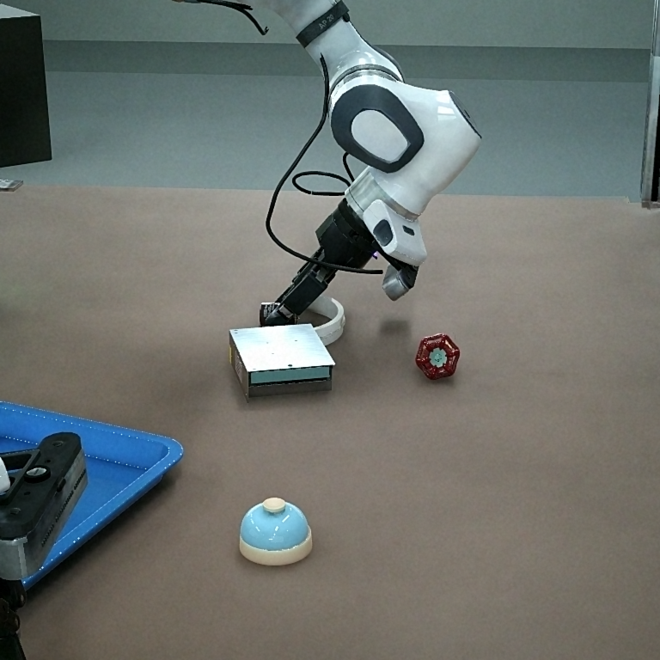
(1) does the camera sit more than 2m from the silver metal box near (297, 368)
(Y/N)
Solution: N
(2) Which has more distance from the camera: the blue bell near (271, 532) or pixel (165, 199)?
Solution: pixel (165, 199)
(3) Give me the range from the camera to pixel (313, 479). I need it in metres. Just the number.
Solution: 1.29
(4) Work out which of pixel (125, 411) and pixel (30, 245) is closer to the camera.
Solution: pixel (125, 411)
